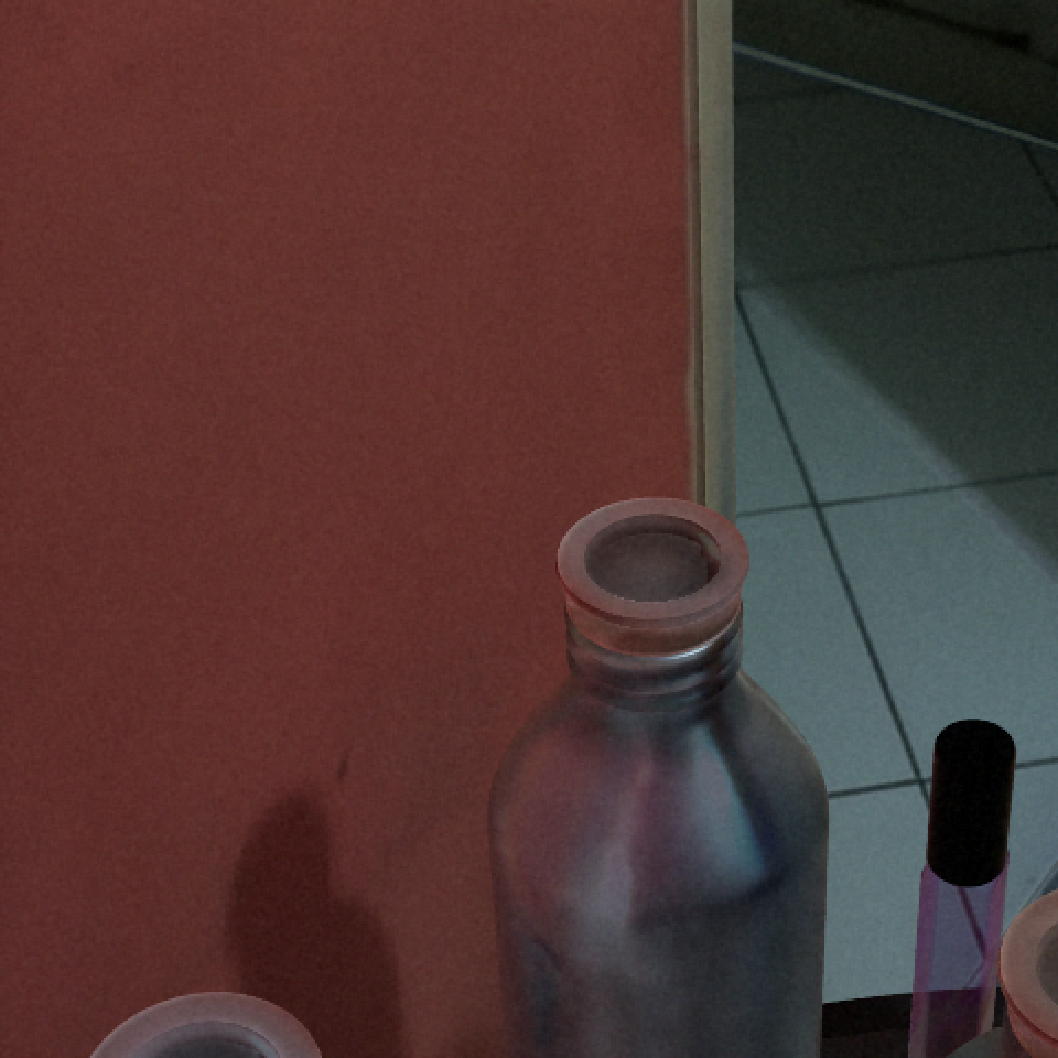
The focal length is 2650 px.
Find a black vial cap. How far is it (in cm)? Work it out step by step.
Position in the image: (968, 821)
Endpoints: (965, 885), (977, 718)
Span in pixels = √((977 - 965)² + (885 - 718)²) = 167 px
Actual span ≈ 3.9 cm
Depth = focal length · actual span / span in pixels = 2650 · 3.9 / 167 = 61.9 cm
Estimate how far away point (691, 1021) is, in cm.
50.9
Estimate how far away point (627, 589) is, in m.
0.480
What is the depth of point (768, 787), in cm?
49.7
